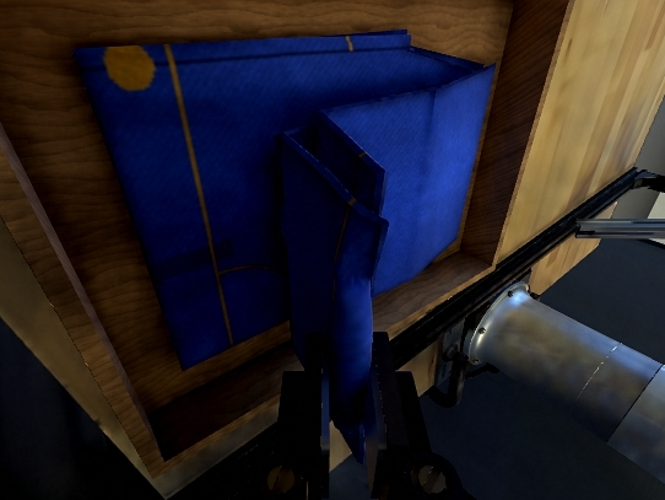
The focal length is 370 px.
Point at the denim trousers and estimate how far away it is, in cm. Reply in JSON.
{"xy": [326, 227], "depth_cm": 12.4}
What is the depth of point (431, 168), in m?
0.22
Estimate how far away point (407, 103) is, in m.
0.19
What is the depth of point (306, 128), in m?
0.16
